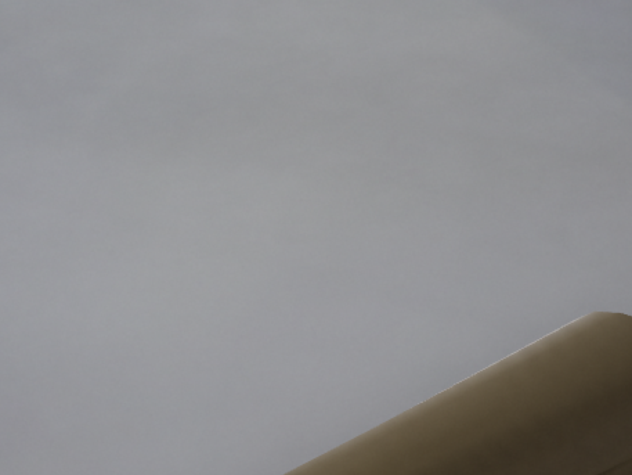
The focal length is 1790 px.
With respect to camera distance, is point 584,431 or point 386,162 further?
point 386,162

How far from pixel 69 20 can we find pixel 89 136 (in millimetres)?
73

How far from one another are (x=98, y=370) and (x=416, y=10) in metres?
0.17

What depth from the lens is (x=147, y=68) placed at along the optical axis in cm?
42.9

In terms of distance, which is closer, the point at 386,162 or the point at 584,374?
the point at 584,374

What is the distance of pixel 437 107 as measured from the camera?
398 mm

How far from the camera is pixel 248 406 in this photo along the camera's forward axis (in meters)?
0.30

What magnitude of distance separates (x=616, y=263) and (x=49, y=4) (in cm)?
20.0

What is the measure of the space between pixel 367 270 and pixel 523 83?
0.09 meters

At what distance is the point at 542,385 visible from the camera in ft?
0.81

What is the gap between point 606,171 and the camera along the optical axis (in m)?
0.36

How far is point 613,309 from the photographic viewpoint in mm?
317

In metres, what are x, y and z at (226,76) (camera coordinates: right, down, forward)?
(-0.021, -0.038, 0.421)

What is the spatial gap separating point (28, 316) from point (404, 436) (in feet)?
0.38

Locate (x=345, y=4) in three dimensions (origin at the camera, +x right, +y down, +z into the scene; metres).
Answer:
(0.007, -0.059, 0.457)

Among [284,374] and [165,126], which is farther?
[165,126]

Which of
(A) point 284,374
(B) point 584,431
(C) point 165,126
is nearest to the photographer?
(B) point 584,431

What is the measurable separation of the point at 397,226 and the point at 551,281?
37 mm

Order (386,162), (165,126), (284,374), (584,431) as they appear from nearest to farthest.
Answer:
(584,431)
(284,374)
(386,162)
(165,126)

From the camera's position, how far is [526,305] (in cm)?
32.0

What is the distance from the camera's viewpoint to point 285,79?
0.42m

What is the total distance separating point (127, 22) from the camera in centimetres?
45.7

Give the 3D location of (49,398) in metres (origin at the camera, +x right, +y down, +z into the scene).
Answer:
(-0.045, 0.027, 0.305)
